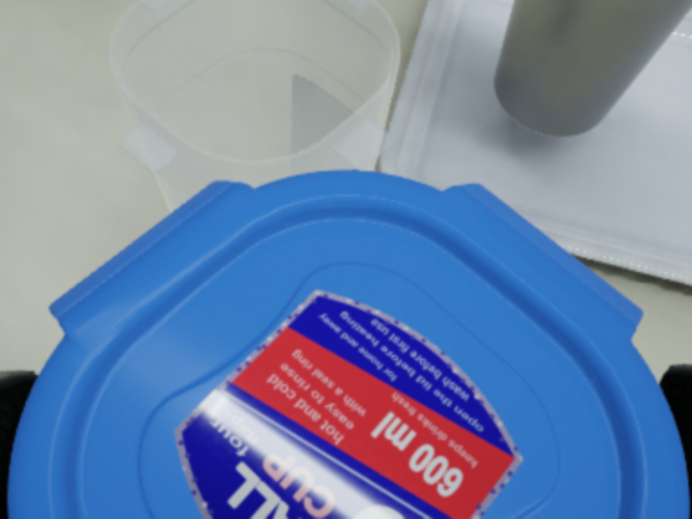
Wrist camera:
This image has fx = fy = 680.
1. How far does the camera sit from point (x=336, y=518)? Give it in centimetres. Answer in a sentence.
Measured from the camera, point (x=336, y=518) is 8.5 cm away.
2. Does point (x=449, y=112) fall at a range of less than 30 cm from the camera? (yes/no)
No
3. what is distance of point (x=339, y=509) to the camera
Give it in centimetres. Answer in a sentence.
The z-distance from the camera to point (x=339, y=509) is 8.5 cm.
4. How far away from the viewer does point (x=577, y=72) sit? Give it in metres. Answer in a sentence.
From the lens, point (x=577, y=72) is about 0.307 m away.
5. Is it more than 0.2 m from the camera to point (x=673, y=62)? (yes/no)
Yes
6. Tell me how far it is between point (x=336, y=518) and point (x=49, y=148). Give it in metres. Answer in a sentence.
From point (x=336, y=518) to point (x=49, y=148) it is 0.342 m.
